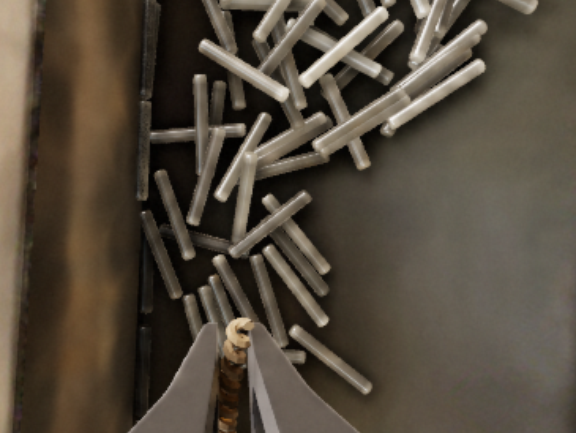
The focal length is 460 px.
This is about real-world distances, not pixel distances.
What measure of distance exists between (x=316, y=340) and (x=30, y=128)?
0.602ft

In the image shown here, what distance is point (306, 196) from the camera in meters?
0.247

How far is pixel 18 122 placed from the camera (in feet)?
0.477

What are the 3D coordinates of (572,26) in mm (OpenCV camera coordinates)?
(144, -99, 257)

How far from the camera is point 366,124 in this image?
9.65 inches

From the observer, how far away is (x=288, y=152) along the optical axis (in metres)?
0.251

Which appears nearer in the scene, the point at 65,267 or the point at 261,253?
the point at 65,267

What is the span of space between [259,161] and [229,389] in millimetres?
157

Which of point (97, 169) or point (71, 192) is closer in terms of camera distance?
point (71, 192)

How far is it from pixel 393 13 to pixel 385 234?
0.395 ft

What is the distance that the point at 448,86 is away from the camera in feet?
0.807

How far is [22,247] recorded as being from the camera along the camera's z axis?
14.5 centimetres

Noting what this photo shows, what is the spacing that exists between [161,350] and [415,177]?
6.94 inches

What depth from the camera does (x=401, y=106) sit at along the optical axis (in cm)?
24.7

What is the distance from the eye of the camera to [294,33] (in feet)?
0.764

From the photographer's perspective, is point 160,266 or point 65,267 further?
point 160,266

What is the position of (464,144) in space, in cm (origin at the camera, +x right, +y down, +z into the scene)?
(9.3, -3.9, 26.0)

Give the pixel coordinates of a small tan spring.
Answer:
(229, 414)

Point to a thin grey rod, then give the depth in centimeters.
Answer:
(145,247), 25.6 centimeters
